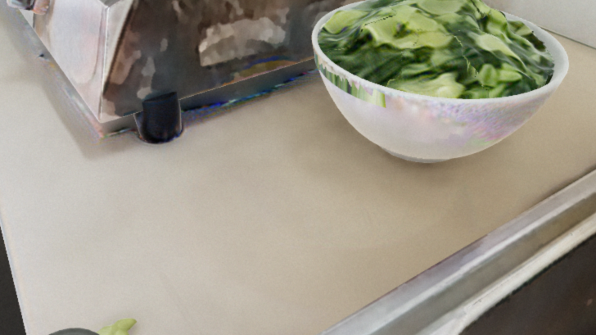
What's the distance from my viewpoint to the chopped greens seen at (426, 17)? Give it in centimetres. about 28.7 centimeters
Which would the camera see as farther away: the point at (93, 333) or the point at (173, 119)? the point at (173, 119)
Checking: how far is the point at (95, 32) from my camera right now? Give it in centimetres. about 29.7 centimeters
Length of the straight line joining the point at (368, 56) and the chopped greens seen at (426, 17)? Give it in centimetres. about 4.3 centimeters
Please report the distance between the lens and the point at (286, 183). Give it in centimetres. about 31.2 centimeters
